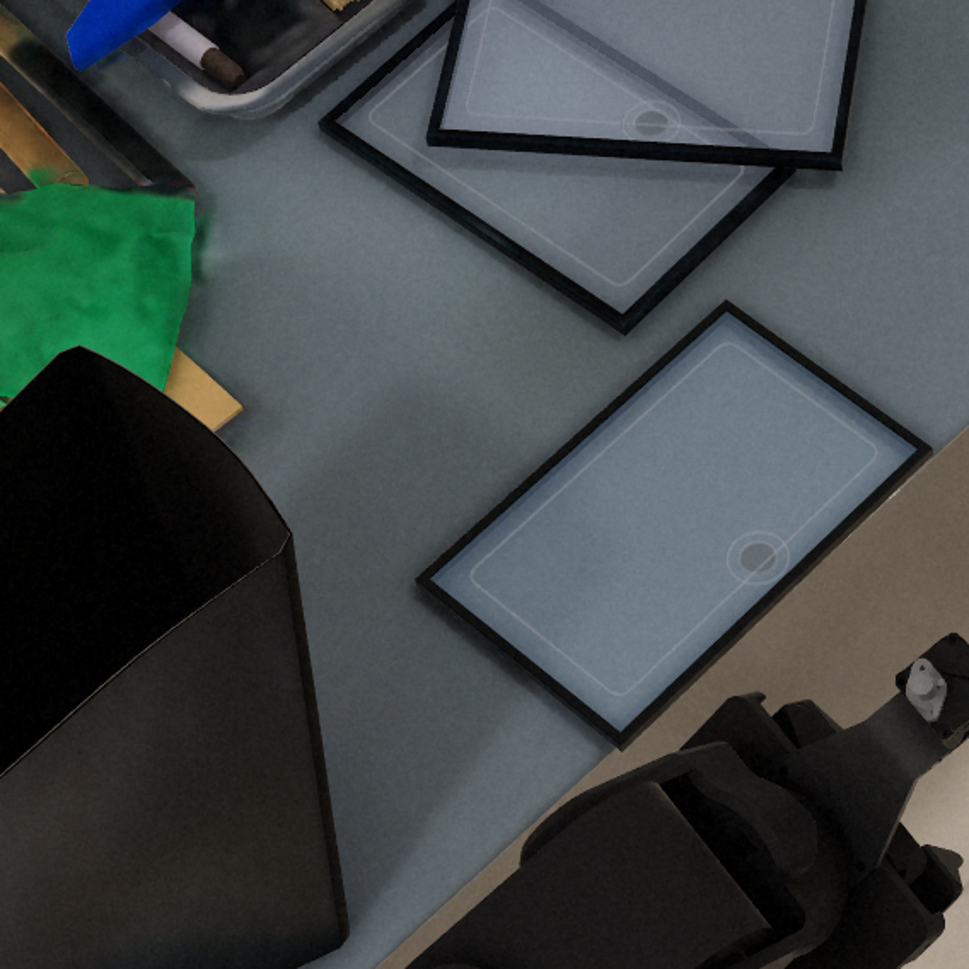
> How far do you reckon the white stick near x=185, y=36 is from the dark stick near x=67, y=82?
0.07 metres
> Along its longest axis, how long is the black-framed rectangular panel near x=693, y=466?
0.24 metres
> Where along the depth axis is the dark stick near x=67, y=82, counting from the camera?
1.83 metres
